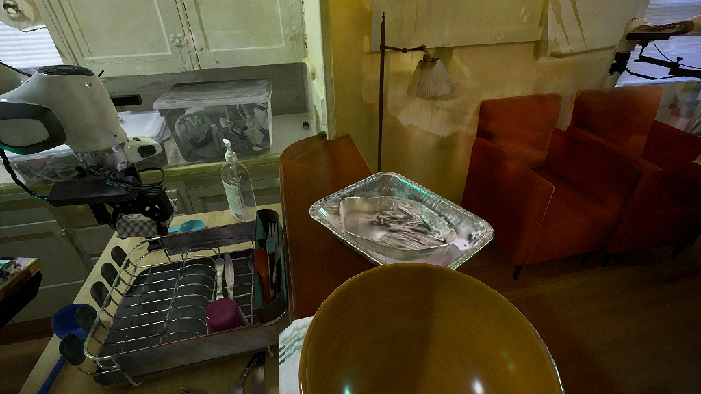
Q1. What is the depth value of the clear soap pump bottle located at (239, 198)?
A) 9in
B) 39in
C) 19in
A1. B

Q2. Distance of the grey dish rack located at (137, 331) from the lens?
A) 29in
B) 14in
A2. A

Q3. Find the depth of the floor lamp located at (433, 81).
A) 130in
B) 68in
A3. B

